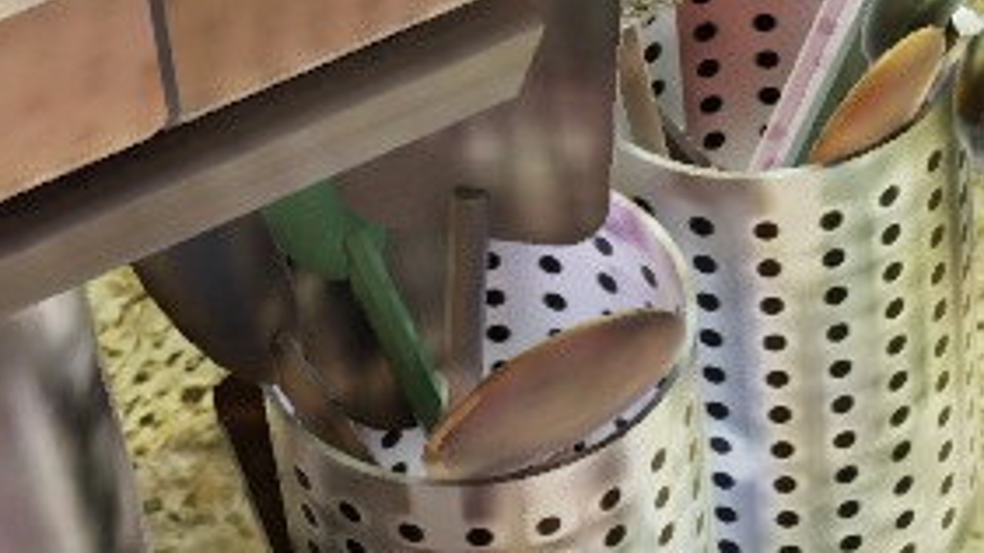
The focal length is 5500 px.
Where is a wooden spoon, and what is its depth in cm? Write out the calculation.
Pixel: (611, 372)
Opposite edges: (434, 478), (679, 315)
Size in the image = √((679 − 434)² + (478 − 315)²) = 294 px
Real size ≈ 7.3 cm
Depth = focal length × real size / size in the image = 5500 × 7.3 / 294 = 136.6 cm
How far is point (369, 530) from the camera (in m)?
1.35
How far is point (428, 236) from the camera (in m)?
1.40
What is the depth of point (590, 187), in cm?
134.8
